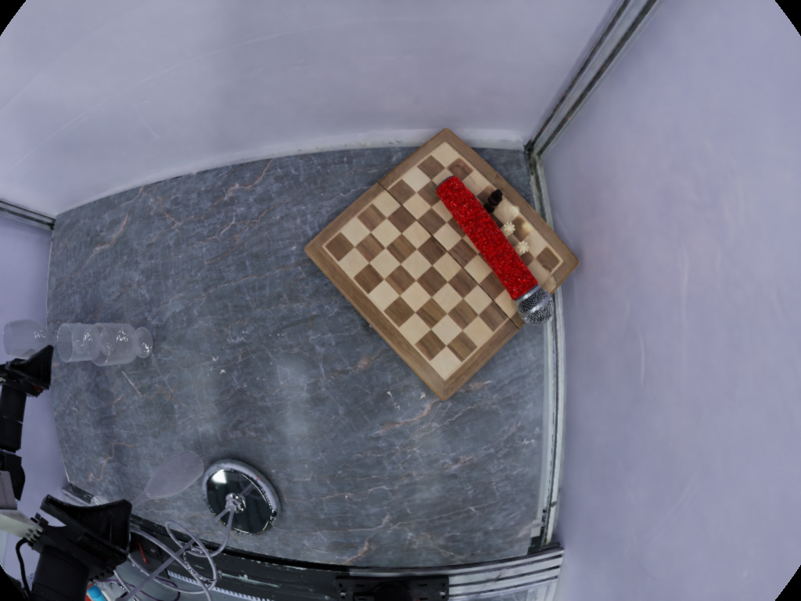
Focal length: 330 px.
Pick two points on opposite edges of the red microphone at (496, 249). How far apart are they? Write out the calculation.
Real span ≈ 4.0 cm
Edges: (484, 258), (509, 241)
Span in pixels = √((509 - 484)² + (258 - 241)²) = 30 px
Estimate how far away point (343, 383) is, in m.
0.46
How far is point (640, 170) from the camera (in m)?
0.28
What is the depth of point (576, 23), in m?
0.24
